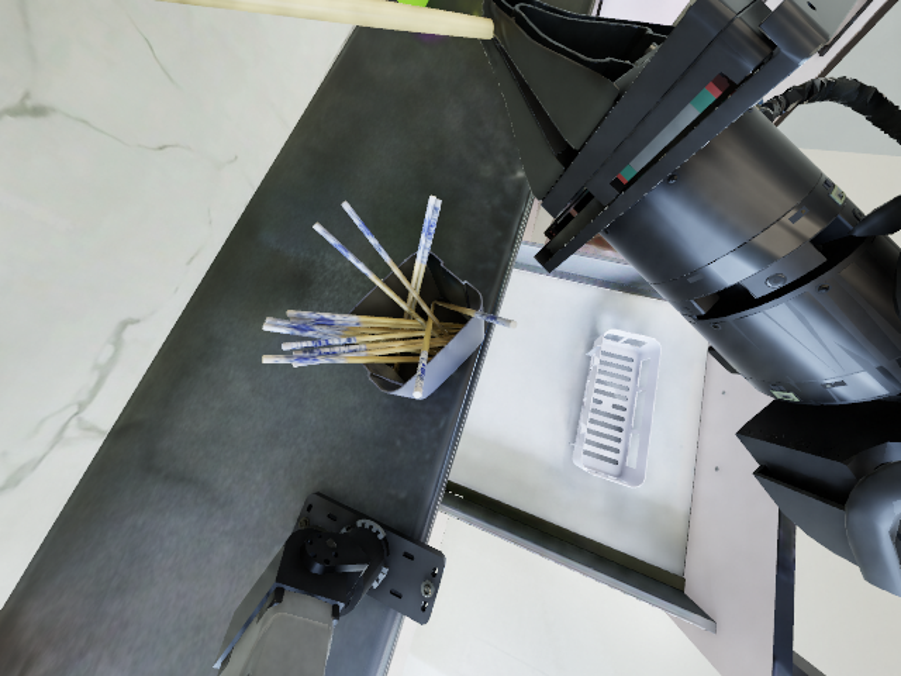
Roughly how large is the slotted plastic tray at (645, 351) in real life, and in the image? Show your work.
Real size ≈ 27.4 cm
Edges: (605, 478), (623, 331)
Size in pixels = √((623 - 605)² + (478 - 331)²) = 148 px
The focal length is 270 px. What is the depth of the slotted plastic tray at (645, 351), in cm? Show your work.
Depth = focal length · real size / size in pixels = 270 · 27.4 / 148 = 50.0 cm
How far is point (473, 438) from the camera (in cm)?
55.2
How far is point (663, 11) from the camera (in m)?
0.719
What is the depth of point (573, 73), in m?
0.089
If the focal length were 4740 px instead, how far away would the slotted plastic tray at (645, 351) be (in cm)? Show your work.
Depth = focal length · real size / size in pixels = 4740 · 27.4 / 148 = 877.5 cm
